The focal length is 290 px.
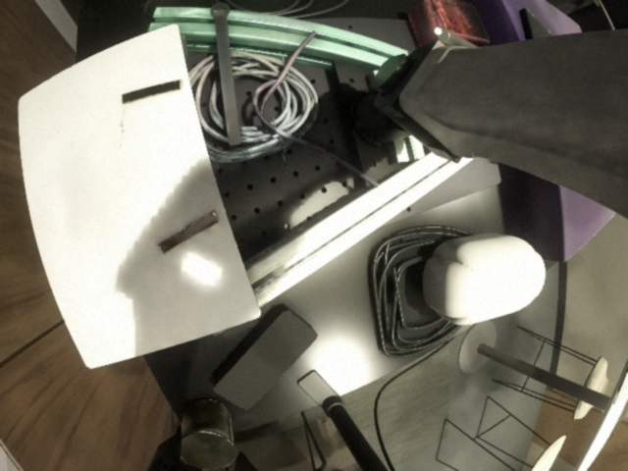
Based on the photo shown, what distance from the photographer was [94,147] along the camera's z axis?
0.665 ft

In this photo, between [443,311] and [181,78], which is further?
[443,311]

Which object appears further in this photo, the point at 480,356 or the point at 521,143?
the point at 480,356

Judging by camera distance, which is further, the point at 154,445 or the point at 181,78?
the point at 154,445

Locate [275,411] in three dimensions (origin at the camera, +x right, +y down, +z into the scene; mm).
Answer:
(-50, 229, 326)

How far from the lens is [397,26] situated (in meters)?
0.329

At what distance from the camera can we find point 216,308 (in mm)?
242

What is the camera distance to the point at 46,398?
1.118ft

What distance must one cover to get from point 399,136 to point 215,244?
20.5cm

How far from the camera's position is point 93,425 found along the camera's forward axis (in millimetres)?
459

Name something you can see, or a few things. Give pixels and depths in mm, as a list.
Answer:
- grey cable coil [216,154]: 262 mm
- dark grey block [260,372]: 287 mm
- white case [464,293]: 285 mm
- dark cable coil [429,340]: 380 mm
- dark grey strap [223,40]: 232 mm
- small white board [133,148]: 214 mm

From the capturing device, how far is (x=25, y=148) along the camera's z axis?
17.9 cm

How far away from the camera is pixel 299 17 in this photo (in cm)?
29.5

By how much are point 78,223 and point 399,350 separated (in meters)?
0.408

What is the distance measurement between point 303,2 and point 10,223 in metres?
0.704

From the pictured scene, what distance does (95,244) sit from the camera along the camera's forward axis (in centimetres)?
21.0

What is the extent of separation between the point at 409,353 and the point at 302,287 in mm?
186

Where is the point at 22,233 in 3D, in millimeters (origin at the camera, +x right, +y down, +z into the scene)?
(-659, -6, 414)
